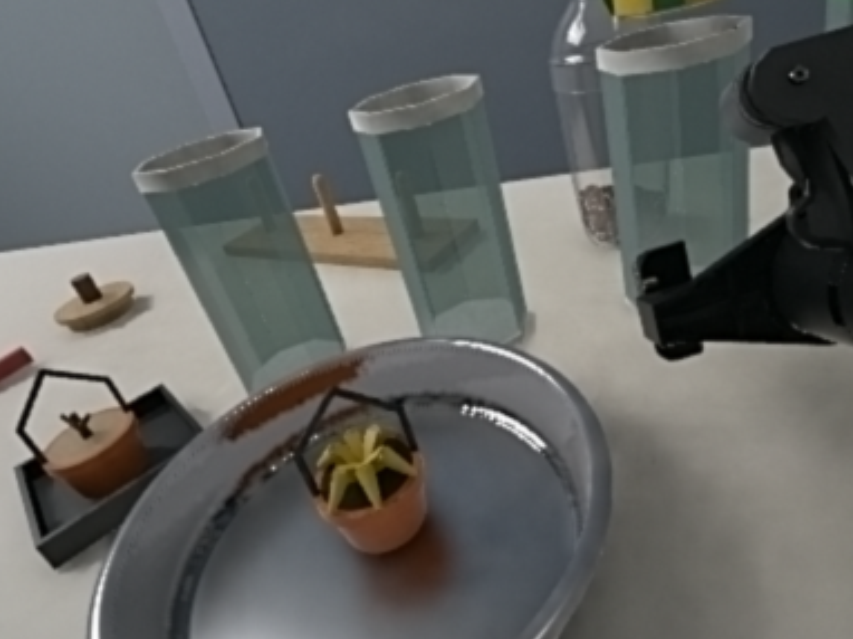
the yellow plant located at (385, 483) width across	2.2 inches
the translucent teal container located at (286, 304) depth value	15.2 inches
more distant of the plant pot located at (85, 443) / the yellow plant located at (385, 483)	the plant pot
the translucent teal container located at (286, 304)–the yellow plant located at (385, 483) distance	6.1 inches
